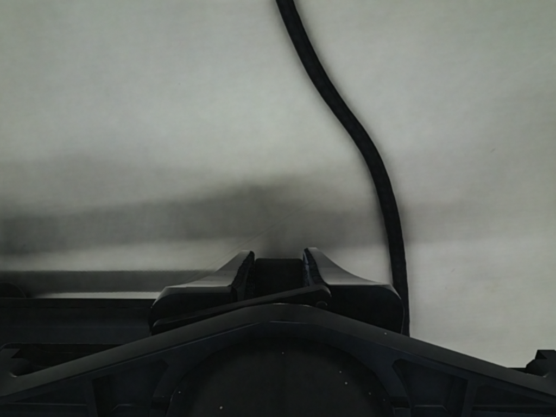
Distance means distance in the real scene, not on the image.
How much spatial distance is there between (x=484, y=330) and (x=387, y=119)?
0.15m

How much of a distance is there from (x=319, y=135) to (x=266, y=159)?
0.03 metres

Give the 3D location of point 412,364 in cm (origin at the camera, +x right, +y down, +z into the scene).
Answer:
(3.4, 3.9, 8.5)

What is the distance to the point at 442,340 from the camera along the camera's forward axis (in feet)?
0.71

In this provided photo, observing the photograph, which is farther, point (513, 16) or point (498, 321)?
point (498, 321)

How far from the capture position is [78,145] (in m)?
0.17

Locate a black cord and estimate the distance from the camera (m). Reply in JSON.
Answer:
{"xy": [398, 247], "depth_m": 0.183}

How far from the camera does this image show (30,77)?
15.9 cm

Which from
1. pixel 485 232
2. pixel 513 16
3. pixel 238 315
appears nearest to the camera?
pixel 238 315

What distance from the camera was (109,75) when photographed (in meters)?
0.16

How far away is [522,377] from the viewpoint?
86mm

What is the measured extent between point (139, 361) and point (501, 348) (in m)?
0.23

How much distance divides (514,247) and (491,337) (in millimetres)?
65

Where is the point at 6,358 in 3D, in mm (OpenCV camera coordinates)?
(-78, 43, 97)

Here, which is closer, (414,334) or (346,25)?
(346,25)

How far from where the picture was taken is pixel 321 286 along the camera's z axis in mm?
91

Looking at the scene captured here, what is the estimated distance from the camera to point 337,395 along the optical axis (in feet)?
0.21

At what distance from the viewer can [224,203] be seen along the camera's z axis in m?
0.18
